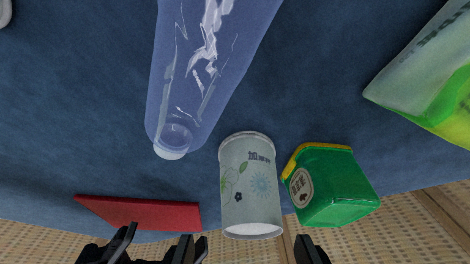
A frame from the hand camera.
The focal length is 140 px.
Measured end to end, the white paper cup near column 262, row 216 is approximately 10.7 cm.
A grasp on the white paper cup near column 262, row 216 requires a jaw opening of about 5.6 cm.
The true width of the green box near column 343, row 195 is 8.9 cm.
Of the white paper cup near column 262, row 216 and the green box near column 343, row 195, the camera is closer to the white paper cup.
